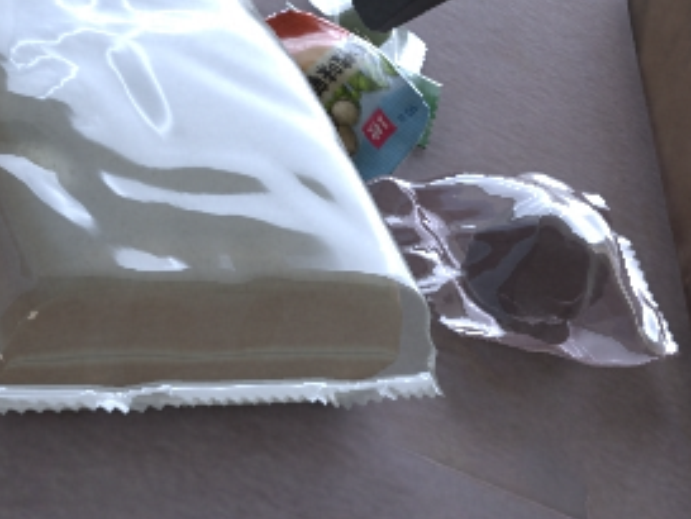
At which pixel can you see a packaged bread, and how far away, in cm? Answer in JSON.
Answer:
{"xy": [191, 226], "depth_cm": 29.2}

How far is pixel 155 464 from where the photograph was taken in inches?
11.54

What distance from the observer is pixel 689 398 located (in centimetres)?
39.8

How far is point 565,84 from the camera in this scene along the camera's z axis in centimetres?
48.3

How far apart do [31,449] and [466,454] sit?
0.317 ft

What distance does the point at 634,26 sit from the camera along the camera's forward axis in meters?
0.530

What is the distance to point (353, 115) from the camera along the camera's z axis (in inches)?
15.09

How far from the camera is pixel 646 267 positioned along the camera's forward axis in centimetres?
43.2

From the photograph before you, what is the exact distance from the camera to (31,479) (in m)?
0.277

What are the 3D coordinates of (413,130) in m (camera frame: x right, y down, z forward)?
(0.017, -0.031, 0.396)

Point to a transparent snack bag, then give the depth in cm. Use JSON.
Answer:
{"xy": [547, 289], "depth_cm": 35.8}

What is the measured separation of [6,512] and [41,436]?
0.019 metres

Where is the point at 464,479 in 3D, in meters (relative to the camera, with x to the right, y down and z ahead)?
(0.024, 0.044, 0.332)

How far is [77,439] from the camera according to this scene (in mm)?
288
